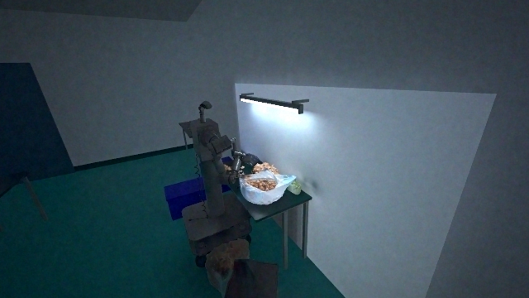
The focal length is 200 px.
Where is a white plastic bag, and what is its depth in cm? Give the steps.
Location: (263, 197)
Opposite edges: (242, 193), (295, 177)
Size in the image = sqrt((295 - 242)^2 + (193 - 177)^2) = 55 px
Real size ≈ 45.6 cm
Depth = focal length * real size / size in the image = 200 * 45.6 / 55 = 165.8 cm
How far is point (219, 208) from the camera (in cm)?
193.1
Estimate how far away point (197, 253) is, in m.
1.753
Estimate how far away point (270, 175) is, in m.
1.780
